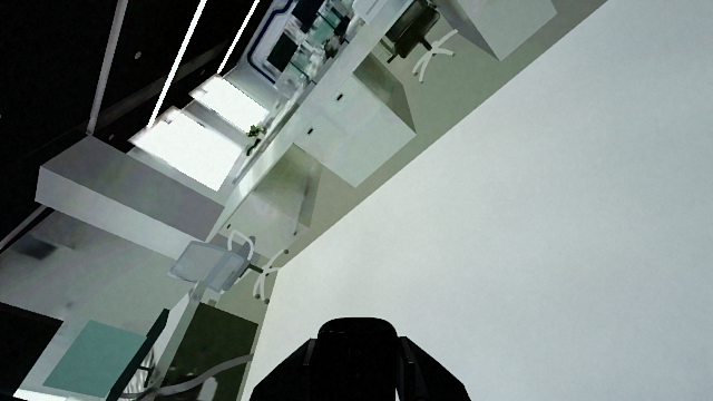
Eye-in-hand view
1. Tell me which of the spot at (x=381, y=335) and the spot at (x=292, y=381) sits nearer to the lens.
spot at (x=292, y=381)
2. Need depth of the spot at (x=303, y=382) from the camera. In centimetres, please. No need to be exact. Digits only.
12
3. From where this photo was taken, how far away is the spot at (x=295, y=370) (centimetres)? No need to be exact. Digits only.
11
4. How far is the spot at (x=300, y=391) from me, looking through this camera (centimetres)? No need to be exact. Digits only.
12
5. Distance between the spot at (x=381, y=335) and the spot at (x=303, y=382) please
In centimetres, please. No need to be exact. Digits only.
4
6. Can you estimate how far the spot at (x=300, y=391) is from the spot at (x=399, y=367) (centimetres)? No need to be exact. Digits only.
4
